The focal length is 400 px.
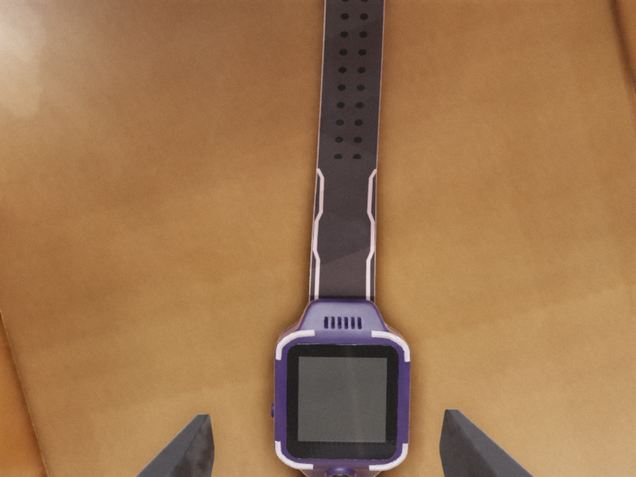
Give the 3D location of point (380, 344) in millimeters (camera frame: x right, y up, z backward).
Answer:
(18, -31, -117)

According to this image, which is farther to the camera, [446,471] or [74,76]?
[74,76]

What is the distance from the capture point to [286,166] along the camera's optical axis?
0.428 feet

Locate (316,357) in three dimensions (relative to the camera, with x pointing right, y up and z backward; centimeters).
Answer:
(0.0, -3.5, -11.8)

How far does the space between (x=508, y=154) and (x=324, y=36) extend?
0.070m

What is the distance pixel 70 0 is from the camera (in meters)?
0.129

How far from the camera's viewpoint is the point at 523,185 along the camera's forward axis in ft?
0.427

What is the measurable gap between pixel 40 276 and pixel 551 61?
18.1cm

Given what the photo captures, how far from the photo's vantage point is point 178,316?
0.133 m

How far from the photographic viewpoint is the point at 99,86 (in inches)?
5.11

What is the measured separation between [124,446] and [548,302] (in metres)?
0.150

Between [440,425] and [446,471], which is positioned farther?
[440,425]

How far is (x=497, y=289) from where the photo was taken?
13.2 centimetres

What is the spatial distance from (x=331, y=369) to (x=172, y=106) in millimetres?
97

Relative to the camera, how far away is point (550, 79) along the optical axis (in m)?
0.128

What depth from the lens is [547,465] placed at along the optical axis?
134 millimetres
